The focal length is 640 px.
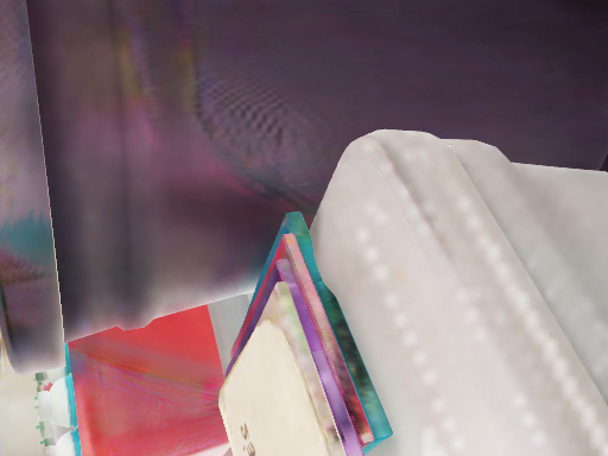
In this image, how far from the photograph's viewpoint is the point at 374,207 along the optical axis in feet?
1.141

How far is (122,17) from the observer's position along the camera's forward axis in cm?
37.2

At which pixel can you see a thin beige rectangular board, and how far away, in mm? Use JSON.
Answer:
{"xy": [277, 386], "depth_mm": 406}

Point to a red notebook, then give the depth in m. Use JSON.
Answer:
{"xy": [362, 430], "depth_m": 0.356}

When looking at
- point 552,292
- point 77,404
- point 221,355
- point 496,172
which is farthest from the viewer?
point 221,355

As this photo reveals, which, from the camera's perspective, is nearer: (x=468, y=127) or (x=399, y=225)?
(x=399, y=225)

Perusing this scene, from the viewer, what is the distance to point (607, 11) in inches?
21.84

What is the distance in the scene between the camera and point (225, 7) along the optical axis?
406mm

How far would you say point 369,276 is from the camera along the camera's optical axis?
367mm

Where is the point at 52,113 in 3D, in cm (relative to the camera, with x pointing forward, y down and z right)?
(36.4, -6.5, -14.3)

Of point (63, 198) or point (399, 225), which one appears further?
point (63, 198)

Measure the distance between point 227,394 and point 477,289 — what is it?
0.298m

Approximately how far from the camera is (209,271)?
48.7 centimetres

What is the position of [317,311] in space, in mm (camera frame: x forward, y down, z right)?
(399, 52, 8)

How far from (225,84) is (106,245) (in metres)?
0.130

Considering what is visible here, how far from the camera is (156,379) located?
68.5 centimetres

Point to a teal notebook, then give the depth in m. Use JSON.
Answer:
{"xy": [302, 230], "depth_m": 0.444}

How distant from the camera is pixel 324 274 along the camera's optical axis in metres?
0.416

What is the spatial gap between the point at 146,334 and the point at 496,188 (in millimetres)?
473

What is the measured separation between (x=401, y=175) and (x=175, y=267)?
0.201 meters
